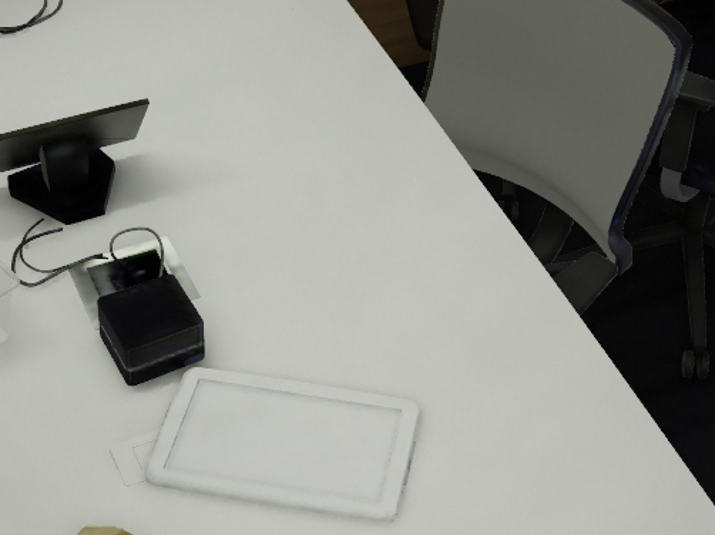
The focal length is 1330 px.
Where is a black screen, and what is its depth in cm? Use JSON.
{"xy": [64, 168], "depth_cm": 207.6}
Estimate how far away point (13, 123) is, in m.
2.263
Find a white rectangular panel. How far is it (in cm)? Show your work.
Location: (274, 437)
Edges: (161, 424), (411, 463)
Size in the image = √((411 − 161)² + (463 − 424)²) = 253 px
True size ≈ 34.1 cm
Depth = focal length × true size / size in the image = 1330 × 34.1 / 253 = 179.3 cm
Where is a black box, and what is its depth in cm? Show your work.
Location: (148, 320)
Edges: (105, 345), (197, 311)
Size in the image = √((197 − 105)² + (345 − 311)²) = 98 px
True size ≈ 14.3 cm
Depth = focal length × true size / size in the image = 1330 × 14.3 / 98 = 194.1 cm
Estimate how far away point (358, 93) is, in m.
2.380
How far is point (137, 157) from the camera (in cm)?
221.4
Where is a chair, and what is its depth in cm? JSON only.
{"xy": [594, 77], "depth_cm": 225.5}
